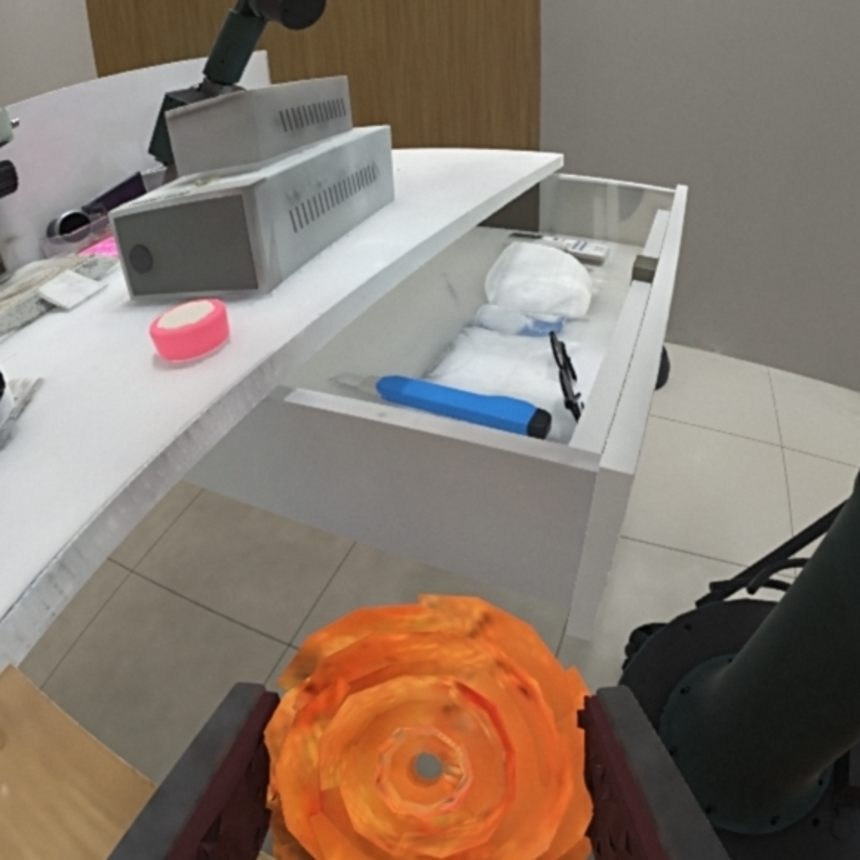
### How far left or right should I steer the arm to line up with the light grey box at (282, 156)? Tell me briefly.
Roughly 5.3 inches to the left.

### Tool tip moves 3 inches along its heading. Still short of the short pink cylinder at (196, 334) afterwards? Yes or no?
Yes

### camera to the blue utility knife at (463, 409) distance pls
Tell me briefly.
16.8 inches.

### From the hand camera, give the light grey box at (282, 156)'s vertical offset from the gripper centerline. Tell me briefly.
Estimate: 9.8 inches up.

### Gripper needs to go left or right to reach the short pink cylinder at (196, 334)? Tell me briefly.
Pretty sure it's left.

